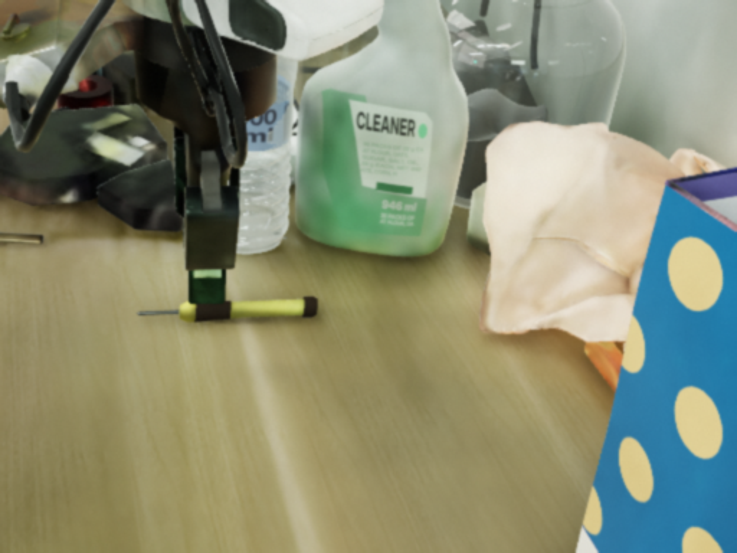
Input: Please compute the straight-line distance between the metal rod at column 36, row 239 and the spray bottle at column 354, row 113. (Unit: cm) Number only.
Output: 23.9
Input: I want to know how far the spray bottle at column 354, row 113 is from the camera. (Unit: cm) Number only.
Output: 66.7
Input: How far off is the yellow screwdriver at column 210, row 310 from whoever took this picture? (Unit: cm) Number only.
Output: 64.3
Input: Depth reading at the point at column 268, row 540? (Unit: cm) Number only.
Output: 50.8
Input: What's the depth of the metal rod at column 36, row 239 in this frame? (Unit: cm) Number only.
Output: 69.9
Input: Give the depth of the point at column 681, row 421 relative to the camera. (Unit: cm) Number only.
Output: 39.0
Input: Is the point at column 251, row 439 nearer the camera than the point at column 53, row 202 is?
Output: yep
